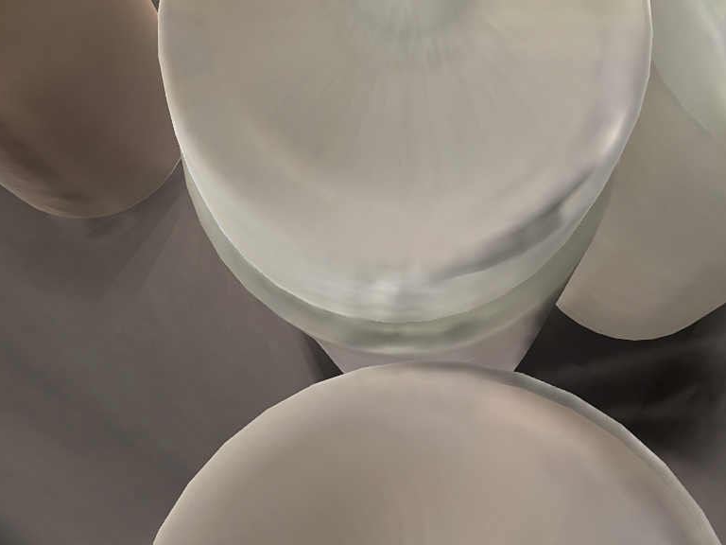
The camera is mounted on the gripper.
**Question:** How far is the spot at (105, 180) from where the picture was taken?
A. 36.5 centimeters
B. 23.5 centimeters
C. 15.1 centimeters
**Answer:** B

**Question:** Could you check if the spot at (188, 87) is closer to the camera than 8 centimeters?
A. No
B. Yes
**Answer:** A

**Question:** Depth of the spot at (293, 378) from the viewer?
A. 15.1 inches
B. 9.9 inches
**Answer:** B

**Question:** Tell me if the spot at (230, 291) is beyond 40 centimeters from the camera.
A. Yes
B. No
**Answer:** B

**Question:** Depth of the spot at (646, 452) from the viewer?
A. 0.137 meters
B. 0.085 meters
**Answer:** B

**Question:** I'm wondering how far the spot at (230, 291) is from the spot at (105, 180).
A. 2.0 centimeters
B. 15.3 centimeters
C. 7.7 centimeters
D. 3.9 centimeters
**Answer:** D

